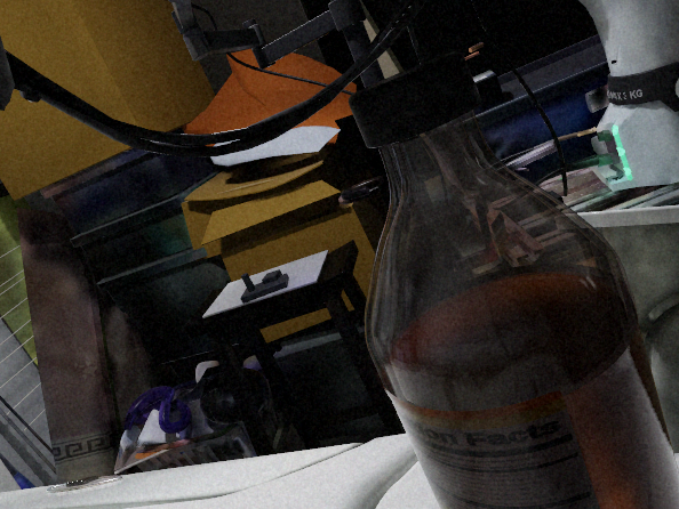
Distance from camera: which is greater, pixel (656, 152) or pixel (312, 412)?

pixel (312, 412)

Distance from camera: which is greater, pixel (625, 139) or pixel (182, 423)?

pixel (182, 423)

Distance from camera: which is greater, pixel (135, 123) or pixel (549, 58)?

pixel (135, 123)

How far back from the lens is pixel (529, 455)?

0.13 meters

